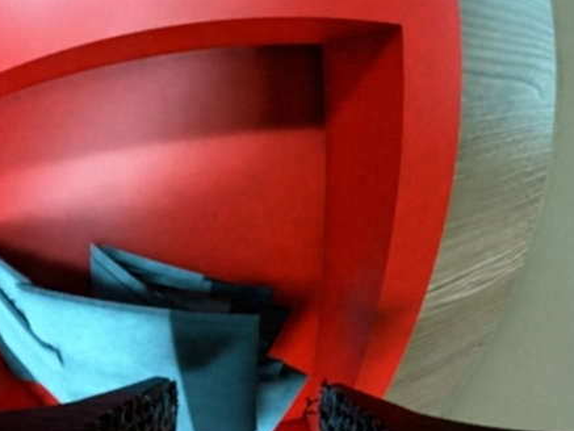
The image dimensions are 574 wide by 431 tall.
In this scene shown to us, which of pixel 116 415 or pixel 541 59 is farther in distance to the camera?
pixel 541 59

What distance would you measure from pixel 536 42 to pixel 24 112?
31.7 centimetres

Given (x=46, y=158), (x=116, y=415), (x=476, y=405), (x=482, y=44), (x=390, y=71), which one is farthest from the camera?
(x=476, y=405)

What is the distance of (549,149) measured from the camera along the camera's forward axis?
0.183 metres

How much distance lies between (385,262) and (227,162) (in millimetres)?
76

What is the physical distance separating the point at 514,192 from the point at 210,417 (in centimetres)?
24.5

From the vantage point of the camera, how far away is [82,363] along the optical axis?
0.081 m

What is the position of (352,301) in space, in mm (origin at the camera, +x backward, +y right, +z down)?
(-122, 28, 37)

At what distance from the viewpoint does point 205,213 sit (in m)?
0.132

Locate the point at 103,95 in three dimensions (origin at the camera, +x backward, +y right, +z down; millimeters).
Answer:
(-98, -74, -49)

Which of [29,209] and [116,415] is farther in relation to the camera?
[29,209]

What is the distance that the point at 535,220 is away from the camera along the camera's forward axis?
0.703 feet

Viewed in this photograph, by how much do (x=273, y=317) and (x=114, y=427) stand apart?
0.119 metres

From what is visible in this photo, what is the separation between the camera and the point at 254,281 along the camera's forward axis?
15.6 centimetres

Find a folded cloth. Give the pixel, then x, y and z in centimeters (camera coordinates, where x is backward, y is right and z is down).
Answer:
(167, 340), at (-7.8, -3.4, 3.8)

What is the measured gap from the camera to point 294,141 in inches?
5.01

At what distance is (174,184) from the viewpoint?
123 mm

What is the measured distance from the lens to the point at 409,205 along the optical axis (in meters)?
0.083
